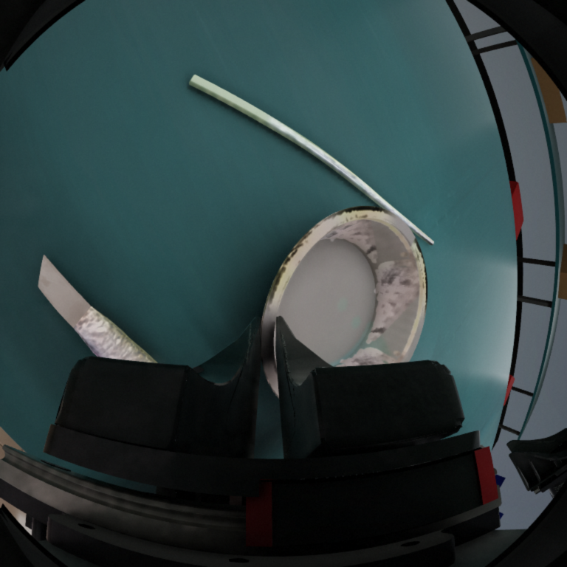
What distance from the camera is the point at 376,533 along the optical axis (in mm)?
21

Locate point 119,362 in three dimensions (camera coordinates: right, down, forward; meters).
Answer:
(-0.023, 0.011, 0.033)

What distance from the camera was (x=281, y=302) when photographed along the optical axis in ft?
0.578

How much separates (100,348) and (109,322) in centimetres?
1.6

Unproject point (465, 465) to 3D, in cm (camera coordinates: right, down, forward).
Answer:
(2.3, 2.3, 2.5)

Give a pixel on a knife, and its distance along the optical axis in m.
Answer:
[52, 286], 0.115 m

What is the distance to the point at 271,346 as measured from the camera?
13.7 centimetres

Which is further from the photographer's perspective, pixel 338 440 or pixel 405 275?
pixel 405 275

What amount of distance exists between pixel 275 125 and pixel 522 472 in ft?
1.797

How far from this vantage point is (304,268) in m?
0.181

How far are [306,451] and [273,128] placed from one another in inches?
7.04

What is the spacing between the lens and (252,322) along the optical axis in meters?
0.131

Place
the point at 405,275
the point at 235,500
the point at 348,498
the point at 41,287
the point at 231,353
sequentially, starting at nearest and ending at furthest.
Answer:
the point at 348,498, the point at 235,500, the point at 231,353, the point at 41,287, the point at 405,275

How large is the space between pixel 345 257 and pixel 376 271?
0.107 ft

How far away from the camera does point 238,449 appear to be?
7.1cm

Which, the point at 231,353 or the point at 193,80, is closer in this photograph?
the point at 231,353

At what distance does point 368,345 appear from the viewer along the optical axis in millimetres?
216

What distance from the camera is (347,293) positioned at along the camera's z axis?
0.204 meters

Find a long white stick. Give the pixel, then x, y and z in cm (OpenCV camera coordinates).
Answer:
(285, 128), at (0.1, -10.1, 16.6)
